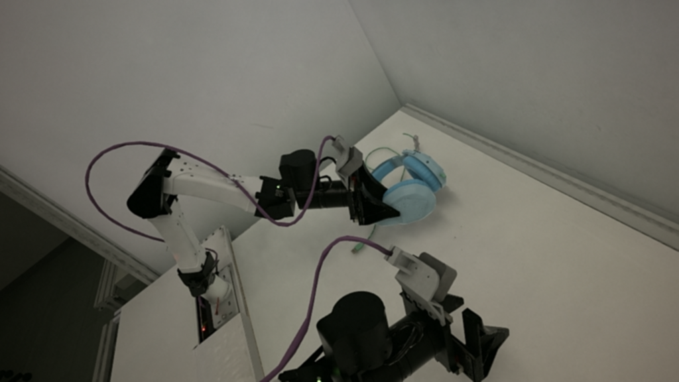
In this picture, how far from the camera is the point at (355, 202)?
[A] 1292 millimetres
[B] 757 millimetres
B
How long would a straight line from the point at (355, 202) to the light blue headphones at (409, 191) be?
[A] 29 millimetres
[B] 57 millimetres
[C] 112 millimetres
C
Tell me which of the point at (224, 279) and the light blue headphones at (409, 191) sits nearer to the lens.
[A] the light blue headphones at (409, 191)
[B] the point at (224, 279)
A
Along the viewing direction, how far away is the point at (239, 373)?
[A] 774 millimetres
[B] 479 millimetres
A
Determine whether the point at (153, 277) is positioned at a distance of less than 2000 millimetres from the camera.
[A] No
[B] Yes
B
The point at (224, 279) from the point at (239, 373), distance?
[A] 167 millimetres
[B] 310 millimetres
B
